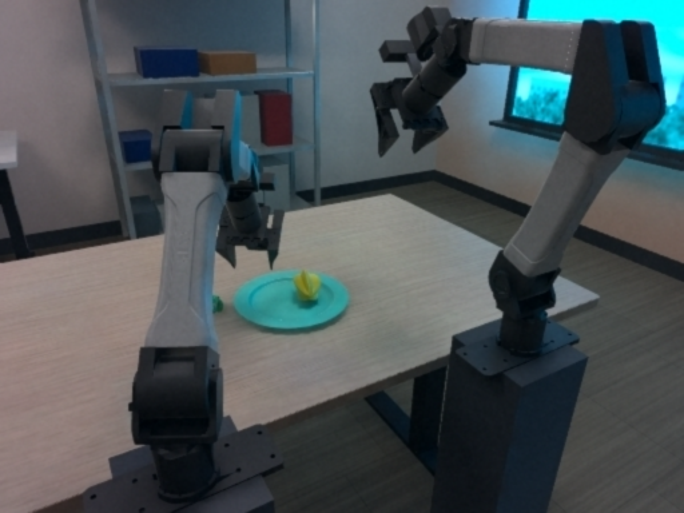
the yellow starfruit @ (305, 281) vs point (303, 250) closest: the yellow starfruit @ (305, 281)
closer to camera (the turquoise plate @ (278, 305) vs point (637, 444)): the turquoise plate @ (278, 305)
direct distance point (637, 444)–the yellow starfruit @ (305, 281): 1405 millimeters
viewer distance to point (282, 369): 893 millimeters
point (561, 489) z-depth: 1563 millimeters
distance from camera to point (509, 422): 719 millimeters
dist point (561, 489) to the turquoise plate @ (278, 305): 1130 millimeters
d(point (472, 275), point (114, 294)): 827 millimeters
